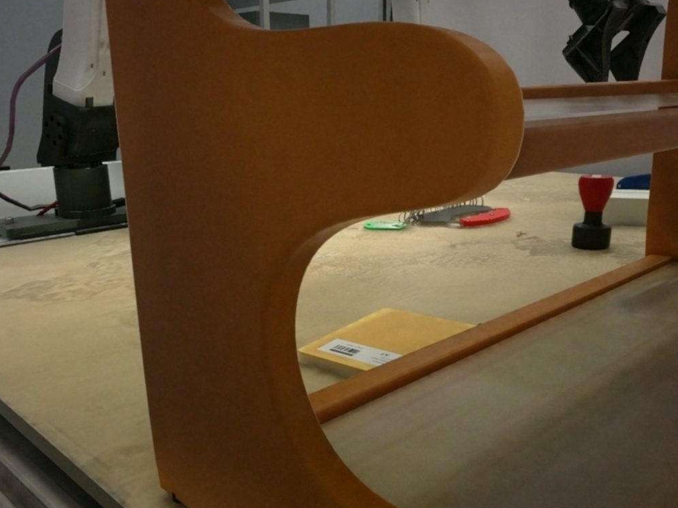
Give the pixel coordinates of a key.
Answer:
(376, 225)

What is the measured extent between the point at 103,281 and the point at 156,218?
1.293 feet

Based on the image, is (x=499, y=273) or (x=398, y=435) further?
(x=499, y=273)

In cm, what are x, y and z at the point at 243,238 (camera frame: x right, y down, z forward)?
(-2.9, -0.5, 20.6)

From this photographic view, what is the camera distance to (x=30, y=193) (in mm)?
1125

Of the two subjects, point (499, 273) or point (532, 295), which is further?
point (499, 273)

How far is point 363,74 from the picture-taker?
0.524 ft

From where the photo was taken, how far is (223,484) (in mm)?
245

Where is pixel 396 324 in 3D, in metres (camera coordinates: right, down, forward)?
(0.038, 0.047, 0.459)

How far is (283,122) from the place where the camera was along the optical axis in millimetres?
183

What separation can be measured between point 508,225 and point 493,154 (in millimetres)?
697

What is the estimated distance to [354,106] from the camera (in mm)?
164

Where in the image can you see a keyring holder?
(491, 219)

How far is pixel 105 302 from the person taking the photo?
54.3 cm

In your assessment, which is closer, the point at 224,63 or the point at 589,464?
the point at 224,63

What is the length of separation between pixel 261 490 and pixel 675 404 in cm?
20.9

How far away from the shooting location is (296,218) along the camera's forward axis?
187mm

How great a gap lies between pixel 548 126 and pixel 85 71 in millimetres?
683

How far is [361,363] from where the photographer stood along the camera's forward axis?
0.39m
